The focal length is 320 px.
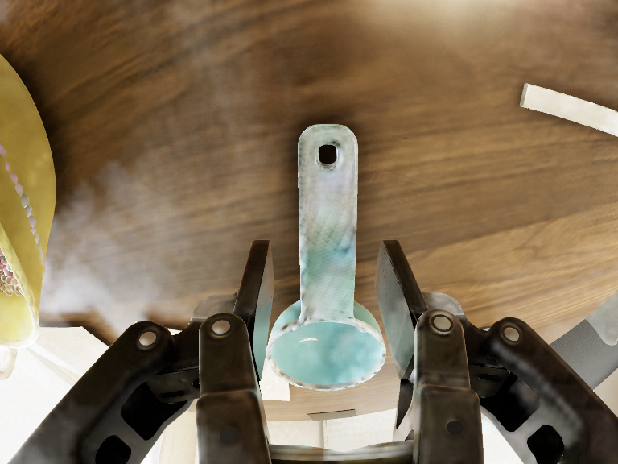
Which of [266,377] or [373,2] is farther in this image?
[266,377]

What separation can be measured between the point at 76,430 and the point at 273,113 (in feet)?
0.367

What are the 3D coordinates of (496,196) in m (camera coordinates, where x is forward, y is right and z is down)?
(0.133, 0.089, -0.017)

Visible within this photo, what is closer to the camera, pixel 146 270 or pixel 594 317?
pixel 146 270

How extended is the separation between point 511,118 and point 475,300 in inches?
4.70

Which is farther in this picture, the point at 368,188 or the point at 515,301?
the point at 515,301

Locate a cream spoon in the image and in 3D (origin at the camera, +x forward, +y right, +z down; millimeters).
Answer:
(587, 110), at (95, 122, -53)

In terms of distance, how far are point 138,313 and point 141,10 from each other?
182 mm

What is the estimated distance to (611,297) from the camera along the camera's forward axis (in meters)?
0.934

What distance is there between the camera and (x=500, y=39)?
0.088m

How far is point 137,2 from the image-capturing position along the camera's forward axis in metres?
0.080

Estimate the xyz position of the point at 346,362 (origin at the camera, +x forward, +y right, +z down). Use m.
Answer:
(0.180, 0.023, 0.079)

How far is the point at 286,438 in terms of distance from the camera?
117.6 cm

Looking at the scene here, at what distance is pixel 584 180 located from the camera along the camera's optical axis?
0.408ft

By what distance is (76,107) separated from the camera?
0.103 metres

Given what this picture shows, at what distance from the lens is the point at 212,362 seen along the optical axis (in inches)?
2.42

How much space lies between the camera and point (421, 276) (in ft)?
0.547

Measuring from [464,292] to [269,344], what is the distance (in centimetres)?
11.9

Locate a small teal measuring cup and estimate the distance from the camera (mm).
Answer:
(335, 348), 187 mm
